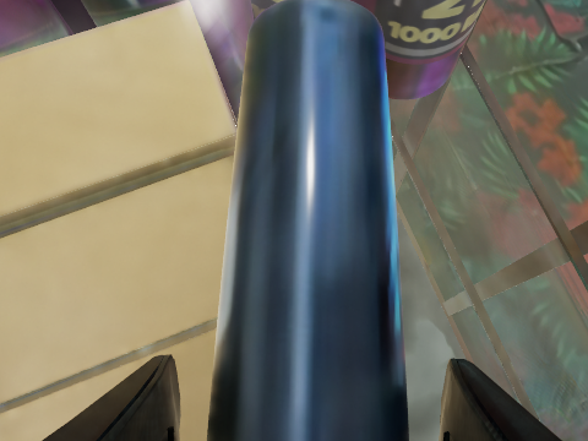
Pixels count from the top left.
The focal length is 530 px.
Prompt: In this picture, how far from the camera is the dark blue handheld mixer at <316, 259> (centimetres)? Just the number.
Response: 8

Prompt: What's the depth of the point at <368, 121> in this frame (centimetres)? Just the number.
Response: 9

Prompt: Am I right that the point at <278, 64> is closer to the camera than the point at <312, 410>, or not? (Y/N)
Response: N

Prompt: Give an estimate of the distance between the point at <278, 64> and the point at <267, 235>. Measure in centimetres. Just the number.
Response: 3

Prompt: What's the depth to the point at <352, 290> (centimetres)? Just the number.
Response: 8

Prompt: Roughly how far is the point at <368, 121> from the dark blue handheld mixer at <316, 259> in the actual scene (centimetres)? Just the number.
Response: 3

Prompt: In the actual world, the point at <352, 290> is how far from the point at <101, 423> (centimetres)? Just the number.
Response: 4

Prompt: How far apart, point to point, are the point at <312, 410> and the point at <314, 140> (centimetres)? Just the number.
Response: 4

